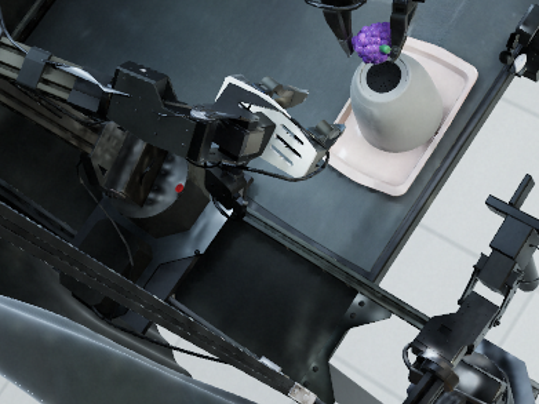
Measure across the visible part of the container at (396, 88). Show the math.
Actual size ~ 12.2 cm
Edges: (354, 114), (439, 93)
Apparent size = sqrt((439 - 354)**2 + (114 - 93)**2) = 88 px
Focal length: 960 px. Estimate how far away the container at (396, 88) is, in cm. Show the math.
Depth = focal length * actual size / apparent size = 960 * 12.2 / 88 = 133.1 cm
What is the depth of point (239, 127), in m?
1.034
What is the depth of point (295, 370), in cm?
129.4
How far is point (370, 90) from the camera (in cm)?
126.7
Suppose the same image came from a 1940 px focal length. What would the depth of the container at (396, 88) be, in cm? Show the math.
Depth = focal length * actual size / apparent size = 1940 * 12.2 / 88 = 269.0 cm
